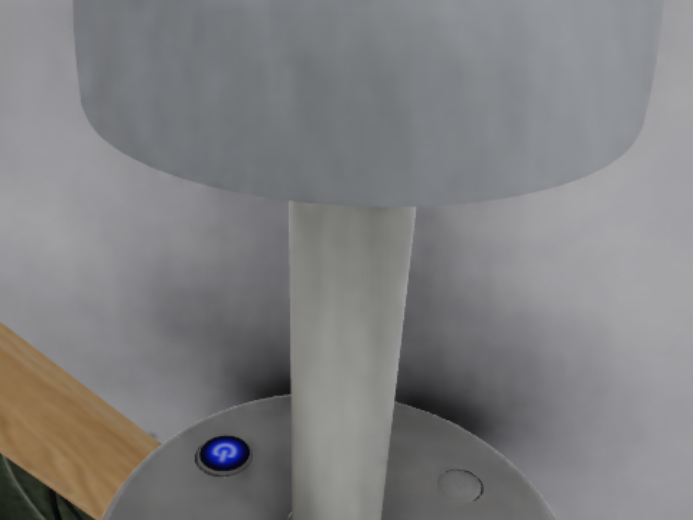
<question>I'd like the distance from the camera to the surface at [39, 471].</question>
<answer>approximately 34.4 cm</answer>
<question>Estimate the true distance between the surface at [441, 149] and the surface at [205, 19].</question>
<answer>approximately 3.0 cm</answer>
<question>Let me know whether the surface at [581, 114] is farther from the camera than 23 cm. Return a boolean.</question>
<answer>false</answer>
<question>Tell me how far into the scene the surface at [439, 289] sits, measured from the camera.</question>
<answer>approximately 21.4 cm</answer>
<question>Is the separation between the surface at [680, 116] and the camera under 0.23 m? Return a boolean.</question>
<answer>true</answer>
